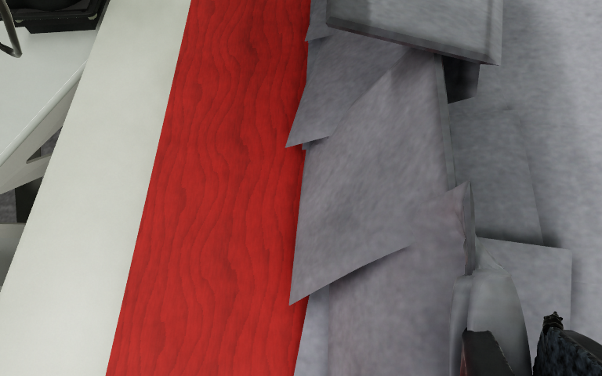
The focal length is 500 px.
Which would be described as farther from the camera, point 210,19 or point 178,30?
point 178,30

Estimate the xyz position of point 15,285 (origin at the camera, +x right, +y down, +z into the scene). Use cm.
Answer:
(-18.2, 6.2, 32.1)

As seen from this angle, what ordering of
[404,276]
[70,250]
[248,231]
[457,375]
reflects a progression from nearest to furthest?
[457,375], [404,276], [248,231], [70,250]

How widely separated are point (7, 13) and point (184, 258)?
139mm

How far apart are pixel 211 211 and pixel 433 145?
0.383 ft

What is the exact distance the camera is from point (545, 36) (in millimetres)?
241

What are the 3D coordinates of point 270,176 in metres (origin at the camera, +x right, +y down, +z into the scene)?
(-0.014, -0.005, 0.235)

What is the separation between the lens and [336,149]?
0.21 metres

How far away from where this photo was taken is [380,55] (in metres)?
0.22

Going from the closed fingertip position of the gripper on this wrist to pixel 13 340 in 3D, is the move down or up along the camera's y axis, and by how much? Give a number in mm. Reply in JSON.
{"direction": "down", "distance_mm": 54}

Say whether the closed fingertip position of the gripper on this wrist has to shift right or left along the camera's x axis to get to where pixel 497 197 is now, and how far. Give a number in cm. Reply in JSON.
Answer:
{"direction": "right", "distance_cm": 3.3}

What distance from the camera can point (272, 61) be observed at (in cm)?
27.0

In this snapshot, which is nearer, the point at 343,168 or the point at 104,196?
the point at 343,168

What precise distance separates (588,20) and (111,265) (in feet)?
0.97

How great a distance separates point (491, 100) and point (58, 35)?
0.40 meters

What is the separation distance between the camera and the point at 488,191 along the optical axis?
204 mm

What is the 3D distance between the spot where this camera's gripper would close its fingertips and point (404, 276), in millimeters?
42

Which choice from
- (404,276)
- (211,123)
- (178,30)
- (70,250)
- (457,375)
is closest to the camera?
(457,375)

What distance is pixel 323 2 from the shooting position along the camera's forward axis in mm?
272

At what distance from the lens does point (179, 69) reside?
279 mm

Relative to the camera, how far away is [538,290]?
0.589 feet

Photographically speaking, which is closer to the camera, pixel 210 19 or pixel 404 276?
pixel 404 276

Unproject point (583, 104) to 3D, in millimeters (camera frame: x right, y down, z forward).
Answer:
(123, -36, 220)

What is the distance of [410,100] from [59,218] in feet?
0.87

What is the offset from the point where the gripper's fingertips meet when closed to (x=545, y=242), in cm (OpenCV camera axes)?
(4.8, -1.7, 8.1)

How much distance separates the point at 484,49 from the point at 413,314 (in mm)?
90

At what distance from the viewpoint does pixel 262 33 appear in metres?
0.28
